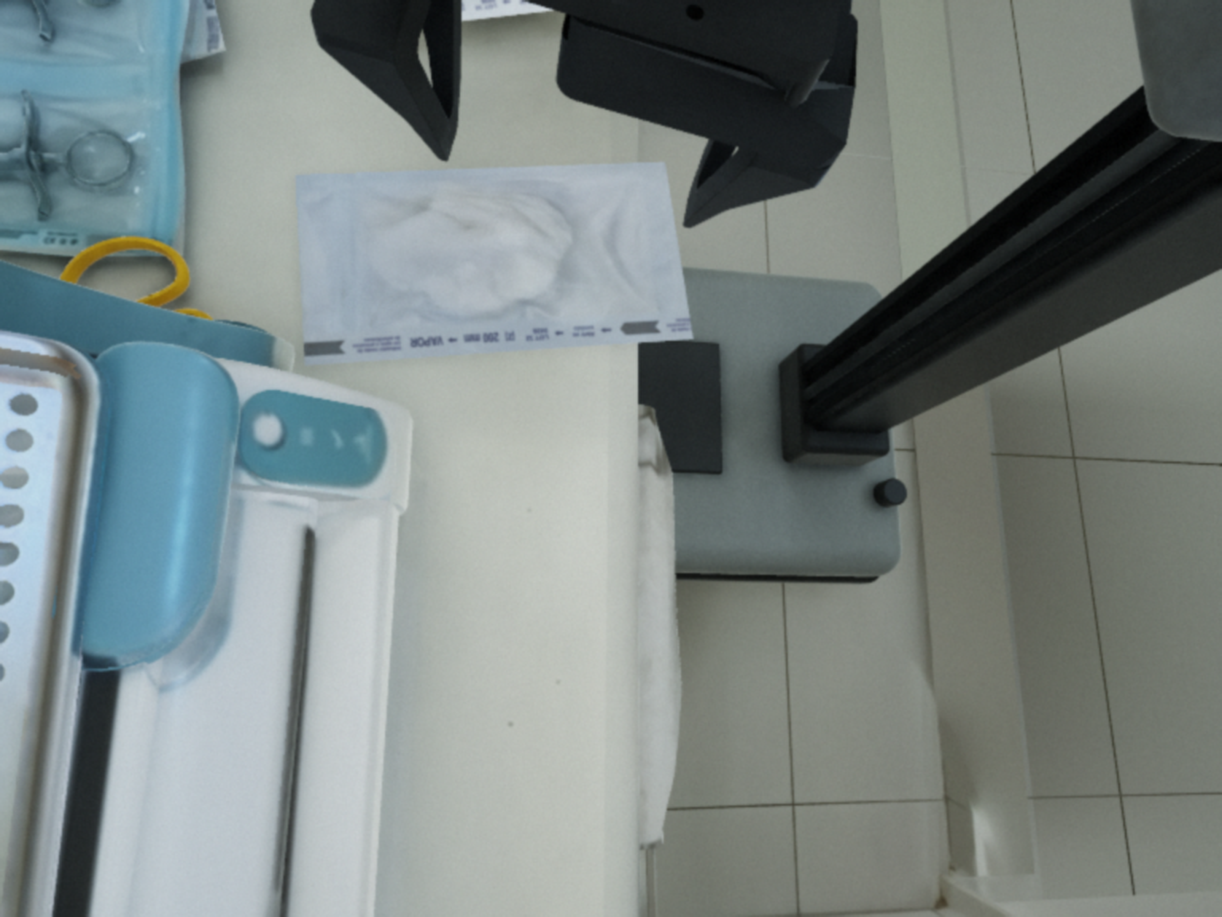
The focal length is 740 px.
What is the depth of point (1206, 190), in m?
0.455
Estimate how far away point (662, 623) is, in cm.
38.4
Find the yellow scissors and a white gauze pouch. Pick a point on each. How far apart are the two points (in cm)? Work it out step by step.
Yellow scissors: pixel (182, 276), depth ≈ 31.8 cm
White gauze pouch: pixel (449, 273), depth ≈ 34.0 cm
Difference in the image plane ≈ 11.1 cm
Depth difference = 34.0 − 31.8 = 2.2 cm
Distance = √(difference in the image plane² + depth difference²) = √(11.1² + 2.2²) = 11.3 cm
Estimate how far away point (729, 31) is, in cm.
15.4
